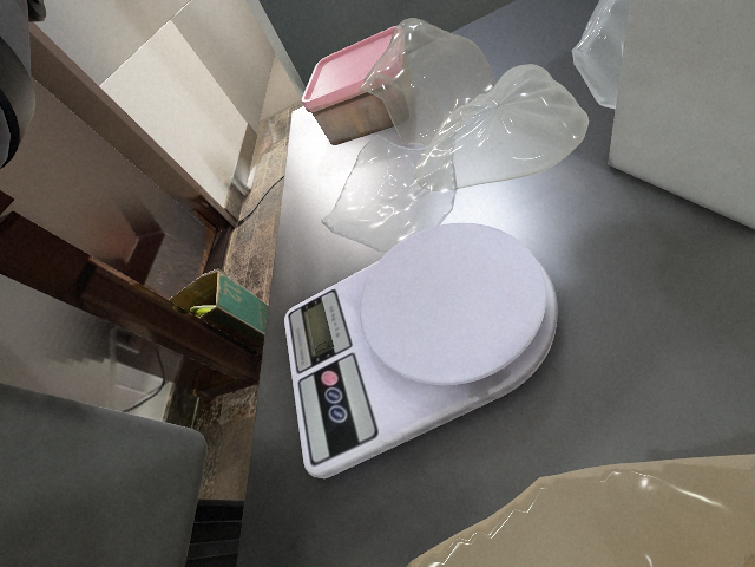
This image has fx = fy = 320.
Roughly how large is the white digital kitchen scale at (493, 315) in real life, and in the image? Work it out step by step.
True size ~ 21.4 cm
Opposite edges: (294, 392), (547, 273)
Size in the image = sqrt((547 - 294)**2 + (392 - 273)**2) = 280 px
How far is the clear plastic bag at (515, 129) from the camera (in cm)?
30.7
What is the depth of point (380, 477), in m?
0.223
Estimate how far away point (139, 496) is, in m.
0.215
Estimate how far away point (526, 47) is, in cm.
46.2
